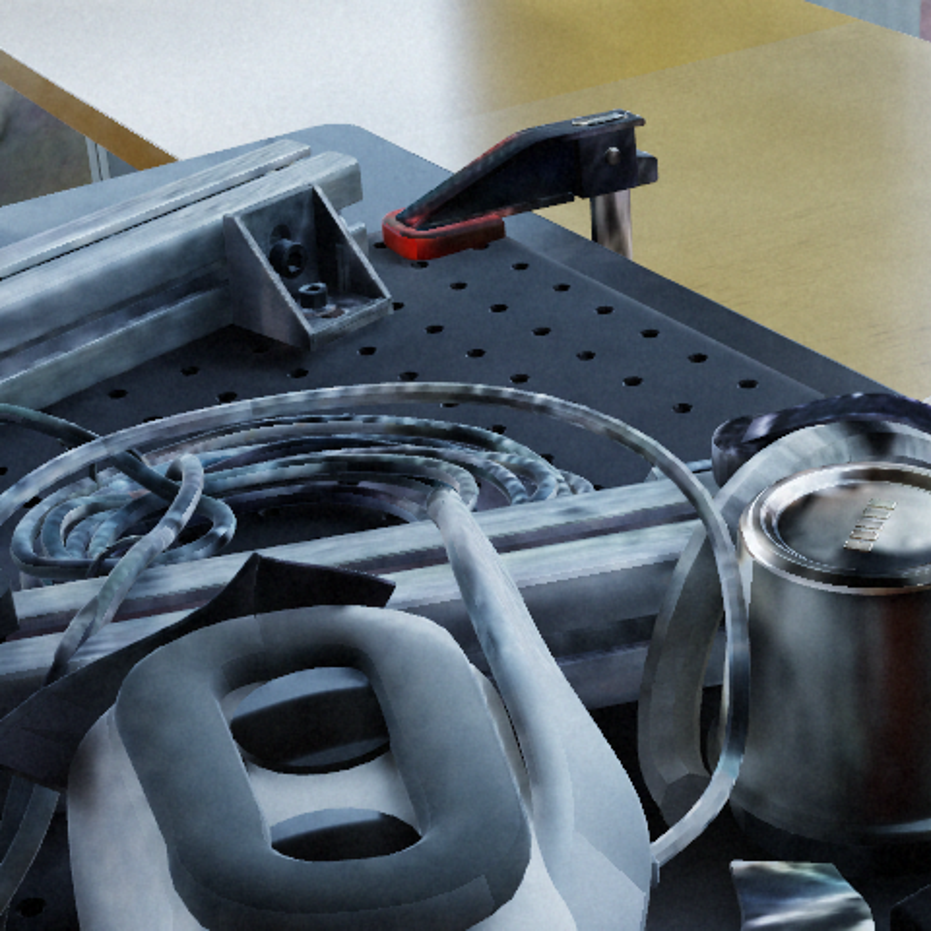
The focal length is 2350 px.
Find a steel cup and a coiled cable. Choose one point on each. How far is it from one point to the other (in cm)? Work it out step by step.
Steel cup: pixel (862, 679), depth: about 50.0 cm
Coiled cable: pixel (179, 481), depth: about 64.4 cm
Gap in the image plane: about 17.7 cm
Depth gap = 64.4 - 50.0 = 14.4 cm
Distance = sqrt(gap in the image plane^2 + depth gap^2) = sqrt(17.7^2 + 14.4^2) = 22.8 cm
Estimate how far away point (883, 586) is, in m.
0.49
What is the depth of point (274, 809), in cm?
42.4
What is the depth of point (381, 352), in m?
0.76
